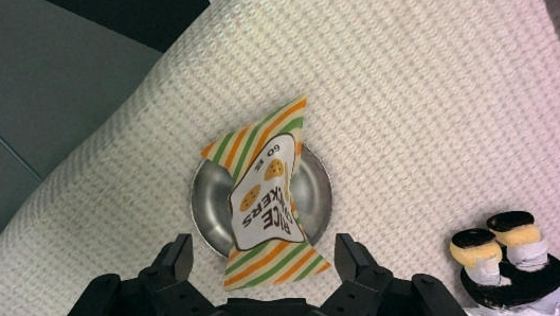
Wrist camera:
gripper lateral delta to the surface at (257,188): 4 millimeters to the left
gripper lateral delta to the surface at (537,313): 242 millimeters to the right
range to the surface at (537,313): 260 millimeters
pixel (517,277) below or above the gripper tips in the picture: below
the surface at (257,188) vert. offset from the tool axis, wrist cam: 18 millimeters up
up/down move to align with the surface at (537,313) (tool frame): 96 millimeters down
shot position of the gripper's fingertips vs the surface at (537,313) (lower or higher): higher
